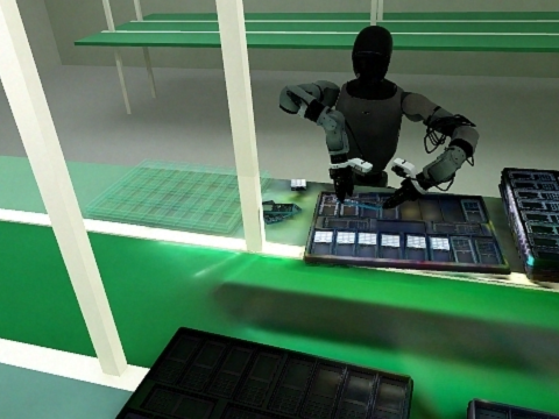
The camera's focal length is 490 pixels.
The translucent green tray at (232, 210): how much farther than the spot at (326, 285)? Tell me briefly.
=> Close to 0.28 meters.
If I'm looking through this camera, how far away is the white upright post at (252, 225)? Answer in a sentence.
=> Its depth is about 1.34 meters.
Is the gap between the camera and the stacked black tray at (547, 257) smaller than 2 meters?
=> yes
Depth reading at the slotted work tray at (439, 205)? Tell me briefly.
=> About 1.53 meters.
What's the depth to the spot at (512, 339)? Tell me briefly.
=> Looks like 1.06 meters.
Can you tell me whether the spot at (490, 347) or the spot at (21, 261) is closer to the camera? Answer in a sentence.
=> That's the spot at (490, 347).
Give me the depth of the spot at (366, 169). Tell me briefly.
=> Approximately 1.36 meters.
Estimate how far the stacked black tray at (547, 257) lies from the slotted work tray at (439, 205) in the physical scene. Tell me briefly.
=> Around 0.39 meters, point to point.
